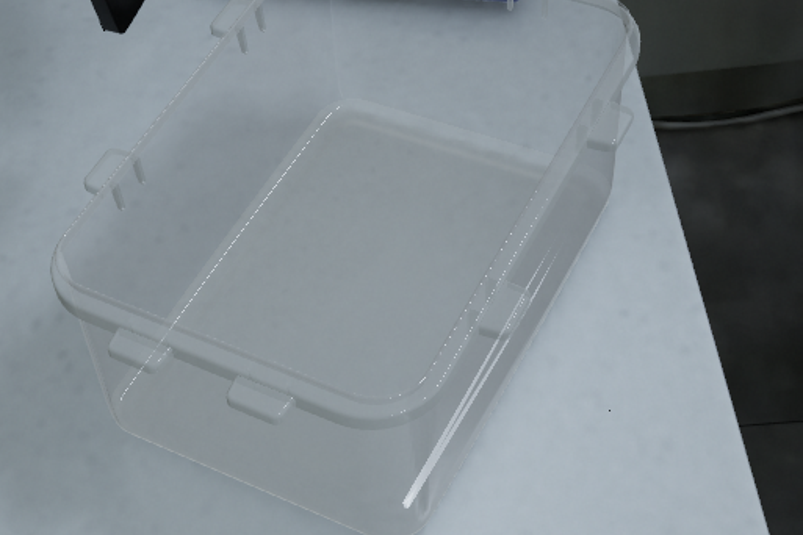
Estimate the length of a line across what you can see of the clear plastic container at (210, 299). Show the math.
Actual size ≈ 13.2 cm
Edge pixels: (167, 104), (547, 311)
Apparent size = √((547 - 167)² + (311 - 104)²) = 433 px
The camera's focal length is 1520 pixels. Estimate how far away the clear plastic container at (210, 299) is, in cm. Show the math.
Depth = focal length · actual size / apparent size = 1520 · 13.2 / 433 = 46.3 cm
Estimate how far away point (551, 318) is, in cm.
48.7
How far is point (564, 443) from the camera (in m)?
0.456
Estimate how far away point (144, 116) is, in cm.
57.6
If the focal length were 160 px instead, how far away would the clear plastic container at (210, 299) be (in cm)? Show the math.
Depth = focal length · actual size / apparent size = 160 · 13.2 / 433 = 4.9 cm
